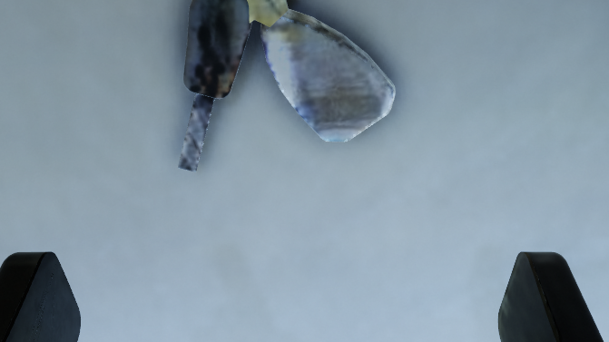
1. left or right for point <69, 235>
Left.
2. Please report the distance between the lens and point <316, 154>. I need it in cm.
Roughly 17 cm.
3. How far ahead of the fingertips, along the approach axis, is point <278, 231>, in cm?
Roughly 6 cm.
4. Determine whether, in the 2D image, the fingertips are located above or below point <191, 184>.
Below.
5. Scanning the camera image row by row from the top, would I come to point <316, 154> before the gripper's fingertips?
Yes.
